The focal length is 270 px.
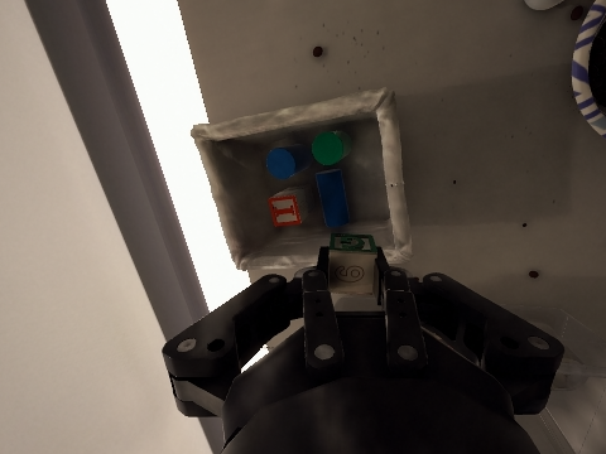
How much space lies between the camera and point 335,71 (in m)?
0.274

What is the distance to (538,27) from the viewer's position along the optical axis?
0.683 ft

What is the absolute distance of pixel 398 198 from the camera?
21.4 cm

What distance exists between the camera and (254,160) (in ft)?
1.041

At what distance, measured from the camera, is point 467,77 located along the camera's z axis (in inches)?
9.35

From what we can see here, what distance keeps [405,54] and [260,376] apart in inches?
11.59

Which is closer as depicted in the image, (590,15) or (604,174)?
(590,15)

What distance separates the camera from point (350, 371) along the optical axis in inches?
3.14

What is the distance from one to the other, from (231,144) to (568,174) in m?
0.346

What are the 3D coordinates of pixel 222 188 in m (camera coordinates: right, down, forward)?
(-0.073, -0.036, 0.264)

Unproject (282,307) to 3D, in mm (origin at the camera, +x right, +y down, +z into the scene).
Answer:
(-9, 40, 134)

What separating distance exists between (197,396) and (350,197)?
249 millimetres

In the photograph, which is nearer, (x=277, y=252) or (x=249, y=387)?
(x=249, y=387)

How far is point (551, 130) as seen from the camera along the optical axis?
0.749 ft

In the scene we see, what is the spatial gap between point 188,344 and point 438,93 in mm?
291

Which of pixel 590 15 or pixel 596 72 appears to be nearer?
pixel 590 15

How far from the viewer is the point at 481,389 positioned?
0.069m
